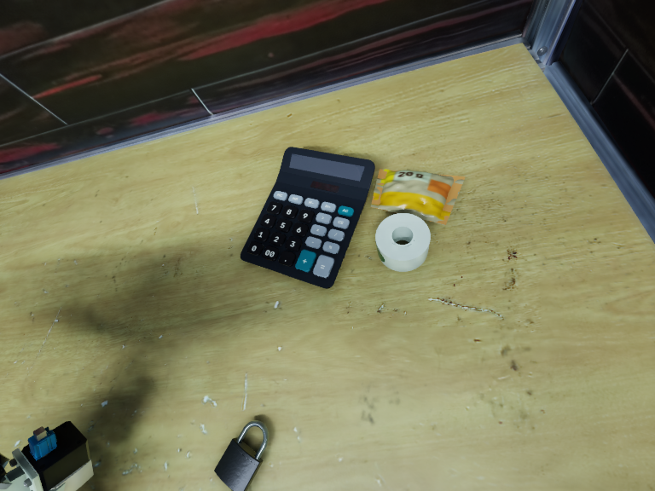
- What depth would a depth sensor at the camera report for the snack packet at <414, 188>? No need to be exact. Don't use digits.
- thirty-three centimetres
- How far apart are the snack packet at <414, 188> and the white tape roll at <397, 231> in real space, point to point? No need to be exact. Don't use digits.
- six centimetres
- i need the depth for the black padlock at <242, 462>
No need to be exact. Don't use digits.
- twenty-six centimetres
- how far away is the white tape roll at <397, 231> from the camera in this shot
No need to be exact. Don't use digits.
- thirty-one centimetres
